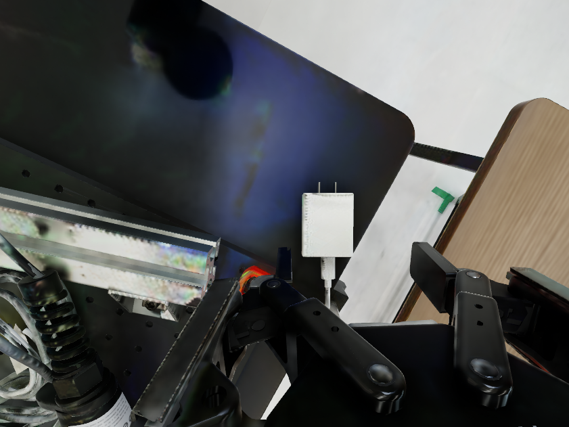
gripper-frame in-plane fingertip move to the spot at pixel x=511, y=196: right by 6.2 inches / up by 0.5 inches
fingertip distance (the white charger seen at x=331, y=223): 1.8 inches
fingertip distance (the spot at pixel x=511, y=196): 7.0 inches
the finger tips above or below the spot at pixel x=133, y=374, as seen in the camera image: above
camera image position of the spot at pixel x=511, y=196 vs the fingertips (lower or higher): higher
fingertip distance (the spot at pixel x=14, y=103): 10.6 inches
